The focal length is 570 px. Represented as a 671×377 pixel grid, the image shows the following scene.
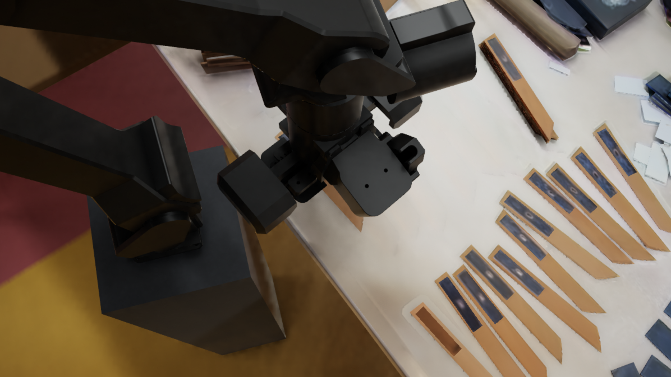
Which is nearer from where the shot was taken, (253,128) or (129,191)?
(129,191)

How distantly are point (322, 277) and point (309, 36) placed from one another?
1.046m

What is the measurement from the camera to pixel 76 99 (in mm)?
1419

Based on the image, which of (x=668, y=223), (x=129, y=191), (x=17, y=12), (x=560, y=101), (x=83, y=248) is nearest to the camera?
(x=17, y=12)

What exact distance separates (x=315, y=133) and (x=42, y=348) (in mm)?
1087

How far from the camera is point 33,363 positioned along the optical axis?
1.215 metres

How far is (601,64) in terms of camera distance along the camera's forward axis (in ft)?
2.074

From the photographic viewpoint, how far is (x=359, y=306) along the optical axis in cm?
53.7

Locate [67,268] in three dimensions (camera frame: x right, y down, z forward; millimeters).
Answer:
(-602, 179, 1283)

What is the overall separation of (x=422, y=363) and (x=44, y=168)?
1.163ft

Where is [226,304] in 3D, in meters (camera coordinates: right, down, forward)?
(-0.123, 0.132, 0.652)

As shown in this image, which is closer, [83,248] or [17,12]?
[17,12]

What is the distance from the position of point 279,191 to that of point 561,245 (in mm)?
290

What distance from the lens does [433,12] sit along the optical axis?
37.5cm

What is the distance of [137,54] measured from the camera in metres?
1.467

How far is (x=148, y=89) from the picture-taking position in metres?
1.436

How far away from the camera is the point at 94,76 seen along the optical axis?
1.442 metres
